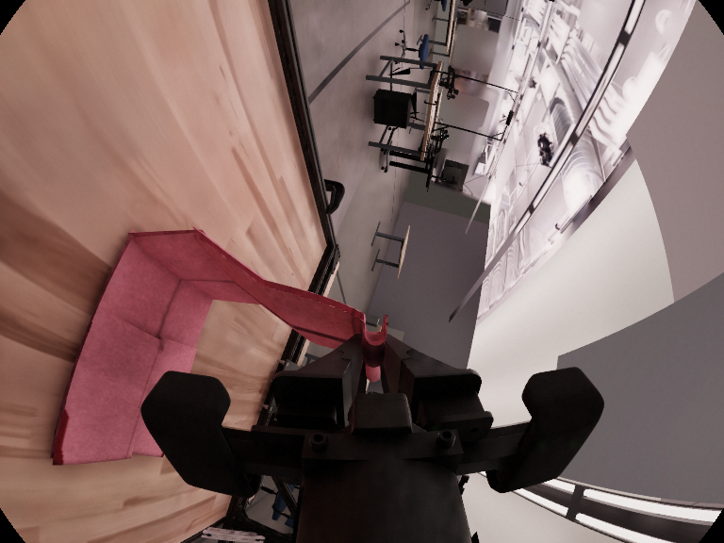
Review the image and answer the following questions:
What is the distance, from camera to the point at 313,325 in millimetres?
210

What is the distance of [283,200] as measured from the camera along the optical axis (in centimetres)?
46.1

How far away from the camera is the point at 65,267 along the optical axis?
139 millimetres

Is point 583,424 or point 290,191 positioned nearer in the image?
point 583,424

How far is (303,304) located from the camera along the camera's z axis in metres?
0.165

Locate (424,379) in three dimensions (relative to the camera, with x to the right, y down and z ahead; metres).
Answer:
(0.024, 0.041, 0.107)

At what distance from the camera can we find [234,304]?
398mm

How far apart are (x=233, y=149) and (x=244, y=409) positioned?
0.456 m

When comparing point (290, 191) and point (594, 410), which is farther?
point (290, 191)

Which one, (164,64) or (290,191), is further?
(290,191)

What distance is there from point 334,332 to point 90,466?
288 mm

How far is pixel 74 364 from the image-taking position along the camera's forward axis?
0.490 ft

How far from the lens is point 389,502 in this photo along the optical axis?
60mm

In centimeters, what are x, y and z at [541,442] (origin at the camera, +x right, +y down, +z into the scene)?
(6.5, 6.2, 8.1)

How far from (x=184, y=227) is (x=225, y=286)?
75 mm

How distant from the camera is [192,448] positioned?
0.269 ft

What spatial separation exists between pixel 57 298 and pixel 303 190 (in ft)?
1.436
